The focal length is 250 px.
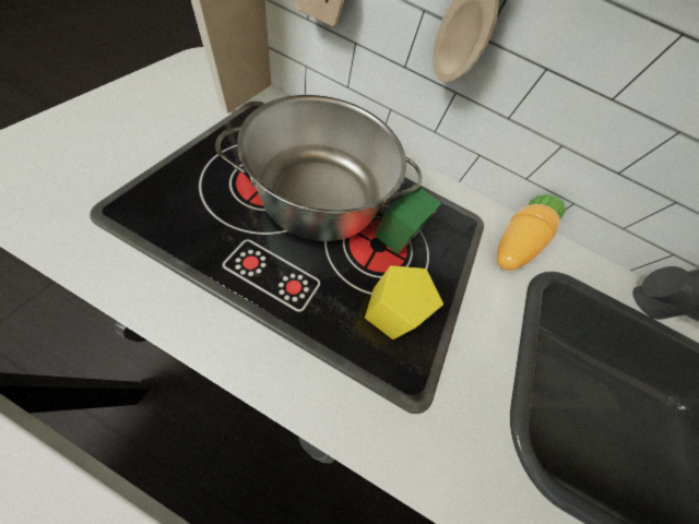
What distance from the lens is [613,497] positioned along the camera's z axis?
213mm

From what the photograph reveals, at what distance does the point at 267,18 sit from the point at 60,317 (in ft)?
2.707

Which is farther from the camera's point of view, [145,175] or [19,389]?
[19,389]

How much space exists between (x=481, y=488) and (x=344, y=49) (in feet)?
1.142

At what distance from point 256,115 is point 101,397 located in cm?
58.0

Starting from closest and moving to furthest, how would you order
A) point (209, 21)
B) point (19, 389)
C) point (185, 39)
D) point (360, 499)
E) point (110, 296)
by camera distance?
point (110, 296)
point (209, 21)
point (19, 389)
point (360, 499)
point (185, 39)

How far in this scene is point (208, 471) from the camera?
54.1 centimetres

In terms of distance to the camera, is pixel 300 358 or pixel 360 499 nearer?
pixel 300 358

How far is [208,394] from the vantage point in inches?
23.70

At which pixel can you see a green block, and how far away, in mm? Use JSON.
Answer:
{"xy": [397, 225], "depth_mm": 189}

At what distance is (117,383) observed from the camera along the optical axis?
50.2cm

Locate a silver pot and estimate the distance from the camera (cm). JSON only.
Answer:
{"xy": [352, 161], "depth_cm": 24.3}

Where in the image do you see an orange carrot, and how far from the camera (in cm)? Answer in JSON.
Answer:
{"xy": [516, 237], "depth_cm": 21.3}

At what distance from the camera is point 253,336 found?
0.541 ft

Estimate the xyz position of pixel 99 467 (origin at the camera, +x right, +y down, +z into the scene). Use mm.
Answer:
(-216, 178, 217)

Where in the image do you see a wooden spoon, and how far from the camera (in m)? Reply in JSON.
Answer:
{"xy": [468, 43], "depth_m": 0.169}

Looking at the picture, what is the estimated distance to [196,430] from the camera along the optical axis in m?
0.568

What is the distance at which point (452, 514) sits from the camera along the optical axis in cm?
14.2

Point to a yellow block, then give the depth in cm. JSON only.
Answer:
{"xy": [411, 305], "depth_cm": 14.9}

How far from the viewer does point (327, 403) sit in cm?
15.5

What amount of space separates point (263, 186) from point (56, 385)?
0.479m

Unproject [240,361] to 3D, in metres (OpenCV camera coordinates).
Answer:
(-0.068, 0.062, 0.157)
